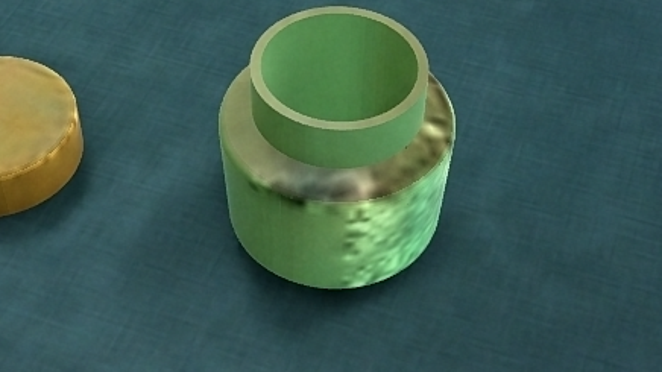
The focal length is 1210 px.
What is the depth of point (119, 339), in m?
0.294
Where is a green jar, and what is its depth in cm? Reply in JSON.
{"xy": [325, 94], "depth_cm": 31.7}
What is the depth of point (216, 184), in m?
0.329
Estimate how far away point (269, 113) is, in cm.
27.6
